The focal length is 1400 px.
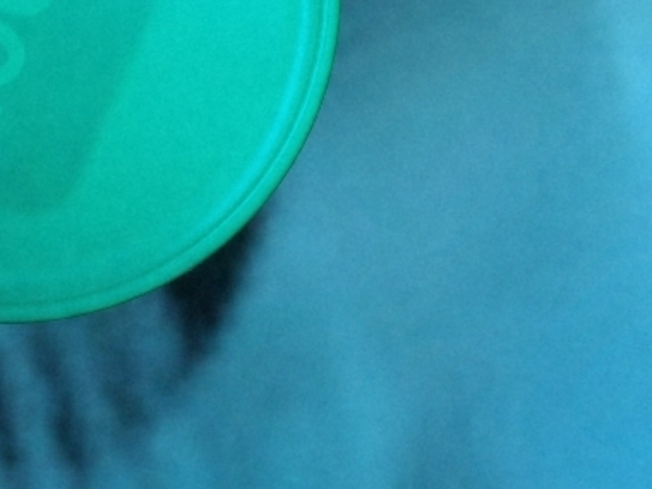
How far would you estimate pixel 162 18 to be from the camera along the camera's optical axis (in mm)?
138

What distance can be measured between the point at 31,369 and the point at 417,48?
81mm

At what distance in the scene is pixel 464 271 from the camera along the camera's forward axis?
22.9 centimetres

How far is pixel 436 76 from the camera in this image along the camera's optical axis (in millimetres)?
226

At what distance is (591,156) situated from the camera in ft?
0.75

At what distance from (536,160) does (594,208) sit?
0.041 feet

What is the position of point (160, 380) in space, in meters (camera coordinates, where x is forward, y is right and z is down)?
(0.228, -0.027, 0.022)

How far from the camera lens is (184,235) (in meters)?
0.14

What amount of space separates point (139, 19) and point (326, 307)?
0.10m

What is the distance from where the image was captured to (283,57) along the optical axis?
13.9cm

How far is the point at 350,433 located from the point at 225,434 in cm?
2.0

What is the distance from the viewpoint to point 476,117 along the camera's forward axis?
0.745 feet

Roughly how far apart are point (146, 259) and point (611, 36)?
11.4cm

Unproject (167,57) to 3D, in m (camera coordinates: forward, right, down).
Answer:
(0.138, -0.016, -0.019)

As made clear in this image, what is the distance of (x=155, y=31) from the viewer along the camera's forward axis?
0.452 ft

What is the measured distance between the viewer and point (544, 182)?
0.750 ft

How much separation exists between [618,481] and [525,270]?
0.04 metres

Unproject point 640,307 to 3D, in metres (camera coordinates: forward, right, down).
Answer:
(0.232, 0.051, 0.010)
